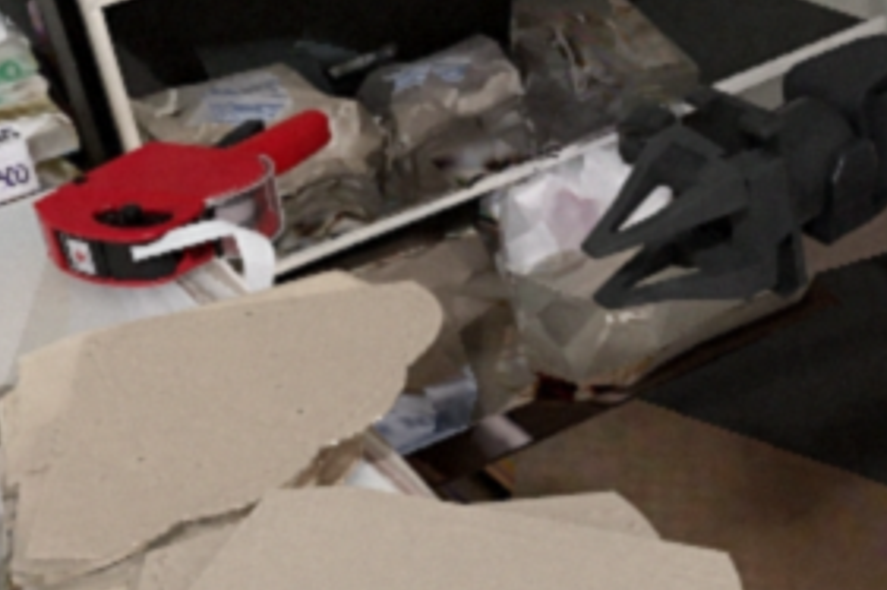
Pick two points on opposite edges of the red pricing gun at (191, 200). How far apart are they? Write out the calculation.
True size ≈ 21.8 cm
Endpoints: (47, 253), (312, 156)
Apparent size = √((312 - 47)² + (253 - 156)²) = 282 px
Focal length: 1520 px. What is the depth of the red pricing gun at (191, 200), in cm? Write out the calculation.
Distance = focal length · true size / apparent size = 1520 · 21.8 / 282 = 117.5 cm
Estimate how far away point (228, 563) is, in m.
0.637
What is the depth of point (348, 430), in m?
0.789
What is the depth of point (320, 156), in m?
1.743
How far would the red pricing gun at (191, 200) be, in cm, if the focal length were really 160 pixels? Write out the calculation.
Distance = focal length · true size / apparent size = 160 · 21.8 / 282 = 12.4 cm
